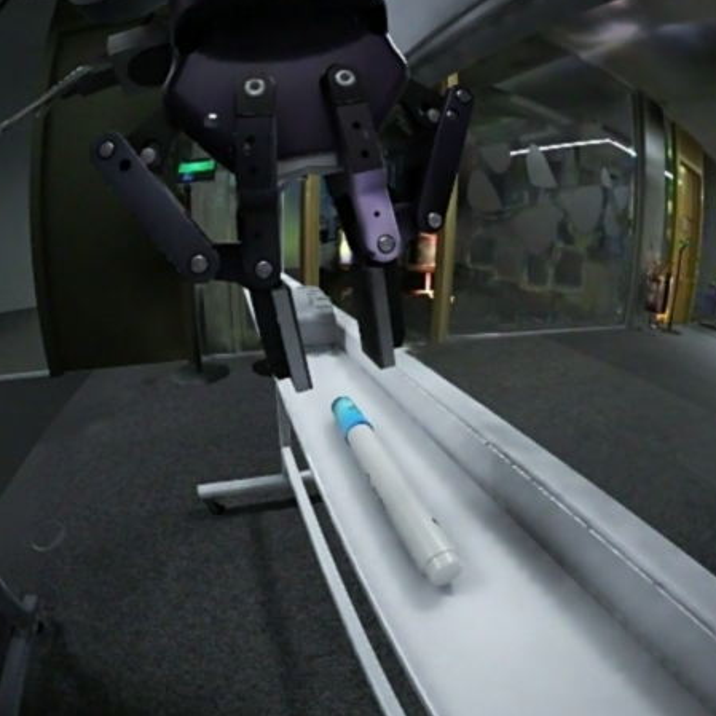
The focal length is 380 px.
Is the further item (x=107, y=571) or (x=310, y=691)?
(x=107, y=571)

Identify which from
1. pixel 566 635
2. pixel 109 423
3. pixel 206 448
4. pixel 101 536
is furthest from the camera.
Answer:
pixel 109 423

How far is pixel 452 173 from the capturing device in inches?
4.70

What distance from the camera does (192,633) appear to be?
0.617 m

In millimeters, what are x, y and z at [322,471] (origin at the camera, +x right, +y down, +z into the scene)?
(-17, 56, 181)

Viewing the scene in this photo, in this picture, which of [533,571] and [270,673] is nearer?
[533,571]

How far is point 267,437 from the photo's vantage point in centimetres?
145.3

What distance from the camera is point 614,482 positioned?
112.6 cm

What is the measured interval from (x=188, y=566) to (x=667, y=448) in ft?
6.280

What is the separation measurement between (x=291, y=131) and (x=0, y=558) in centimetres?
131.7

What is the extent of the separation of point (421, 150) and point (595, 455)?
1.590 m

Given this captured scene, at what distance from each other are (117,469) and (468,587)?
4.678ft

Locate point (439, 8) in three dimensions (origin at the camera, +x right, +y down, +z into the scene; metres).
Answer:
(0.042, -0.181, 0.135)

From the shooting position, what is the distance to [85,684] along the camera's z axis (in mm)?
417

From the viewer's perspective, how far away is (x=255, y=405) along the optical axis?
67.65 inches

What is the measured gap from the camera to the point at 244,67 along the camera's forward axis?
8.9 cm

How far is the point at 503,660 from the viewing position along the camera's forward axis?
82mm

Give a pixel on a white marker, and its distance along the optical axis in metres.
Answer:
[375, 466], 0.163 metres
